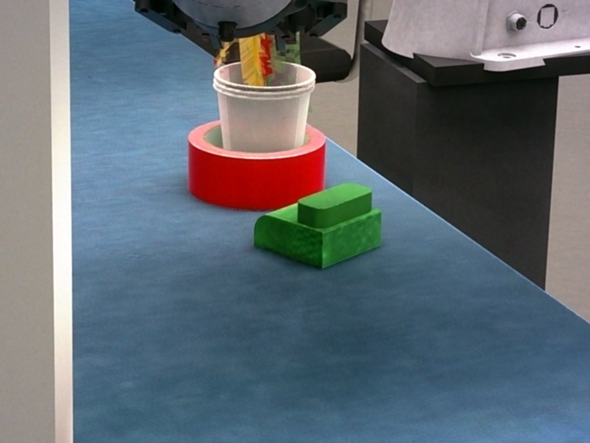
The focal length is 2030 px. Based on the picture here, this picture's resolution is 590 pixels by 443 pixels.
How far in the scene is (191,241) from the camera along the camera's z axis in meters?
1.405

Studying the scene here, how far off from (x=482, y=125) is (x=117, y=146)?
38.8 cm

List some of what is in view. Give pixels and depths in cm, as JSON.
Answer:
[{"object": "green toy block", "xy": [347, 212], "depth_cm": 137.1}, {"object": "cup", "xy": [288, 92], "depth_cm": 145.7}]

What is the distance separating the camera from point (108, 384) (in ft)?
3.866

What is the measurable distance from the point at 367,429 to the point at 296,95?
0.395 m

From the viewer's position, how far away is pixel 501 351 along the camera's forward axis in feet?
4.048

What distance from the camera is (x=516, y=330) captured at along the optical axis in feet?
4.155

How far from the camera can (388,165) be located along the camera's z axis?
1886 mm

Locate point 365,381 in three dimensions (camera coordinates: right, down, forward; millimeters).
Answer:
(41, 94, 1189)

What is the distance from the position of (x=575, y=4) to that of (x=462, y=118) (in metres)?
0.150

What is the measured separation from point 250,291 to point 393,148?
1.883 feet

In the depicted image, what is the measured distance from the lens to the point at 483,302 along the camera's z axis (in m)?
1.308

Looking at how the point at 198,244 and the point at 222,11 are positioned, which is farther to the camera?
the point at 198,244

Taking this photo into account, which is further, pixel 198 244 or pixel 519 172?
pixel 519 172

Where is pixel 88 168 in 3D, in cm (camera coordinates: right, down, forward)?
(-15.8, -4.1, 155.2)

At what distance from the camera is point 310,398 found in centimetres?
116.5

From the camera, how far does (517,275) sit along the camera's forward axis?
135.5 centimetres

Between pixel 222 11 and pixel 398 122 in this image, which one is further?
pixel 398 122
